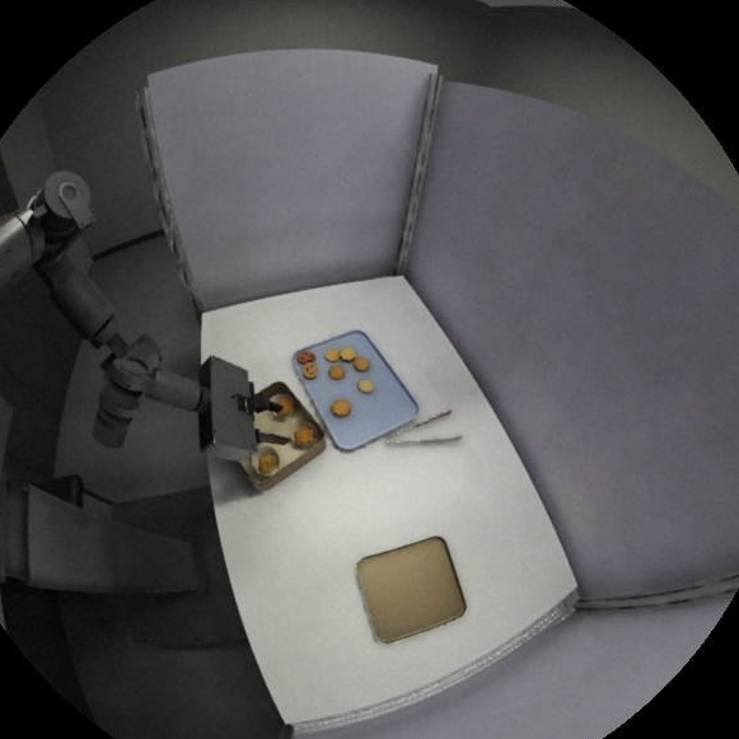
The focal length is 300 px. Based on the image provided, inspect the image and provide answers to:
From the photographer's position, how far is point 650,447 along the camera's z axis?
326mm

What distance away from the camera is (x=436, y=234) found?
31.63 inches

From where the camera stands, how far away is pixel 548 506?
22.82 inches

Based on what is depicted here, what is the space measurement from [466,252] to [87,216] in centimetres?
84.3

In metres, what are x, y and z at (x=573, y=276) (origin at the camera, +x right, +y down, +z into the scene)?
(0.367, -0.170, 0.434)

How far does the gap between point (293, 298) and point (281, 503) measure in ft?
2.04

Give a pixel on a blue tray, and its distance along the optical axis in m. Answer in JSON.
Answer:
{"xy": [369, 412], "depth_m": 0.685}

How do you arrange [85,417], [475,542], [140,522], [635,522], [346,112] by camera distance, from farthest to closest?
[85,417] → [140,522] → [346,112] → [475,542] → [635,522]

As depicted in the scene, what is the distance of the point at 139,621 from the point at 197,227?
123.0 centimetres

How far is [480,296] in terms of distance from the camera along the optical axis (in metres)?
0.71

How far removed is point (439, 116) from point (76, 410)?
2427mm

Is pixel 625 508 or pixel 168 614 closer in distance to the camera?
pixel 625 508

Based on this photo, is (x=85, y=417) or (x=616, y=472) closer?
(x=616, y=472)

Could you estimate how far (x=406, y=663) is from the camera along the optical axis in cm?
36.1

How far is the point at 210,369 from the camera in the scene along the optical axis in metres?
0.44

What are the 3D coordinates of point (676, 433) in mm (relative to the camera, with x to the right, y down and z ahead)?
(476, 90, 278)

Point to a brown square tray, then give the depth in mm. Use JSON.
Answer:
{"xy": [407, 580], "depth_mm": 470}

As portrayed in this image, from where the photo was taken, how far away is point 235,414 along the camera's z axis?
435 mm

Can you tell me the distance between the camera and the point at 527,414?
629 millimetres
